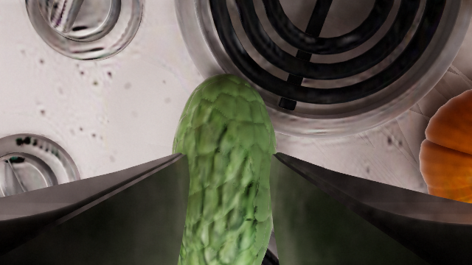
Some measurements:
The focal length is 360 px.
Which way must you shift to be aligned with pixel 466,187: left or right?
1) left
2) right
Answer: 2
In which lateral direction, left or right, does pixel 459,140 sit relative to the gripper?
1) left
2) right
Answer: 2
How far do I need to slide sideways to line up with pixel 237,48?
Answer: right by 0.3 centimetres
how far till the fingertips are even with pixel 459,140
1) 2.0 centimetres
2) 0.8 centimetres
3) 3.0 centimetres
4) 1.3 centimetres
Answer: 3
Estimate how much forward motion is left before the fingertips draw even with pixel 237,48.
1) 6.7 centimetres
2) 10.5 centimetres
Answer: 1
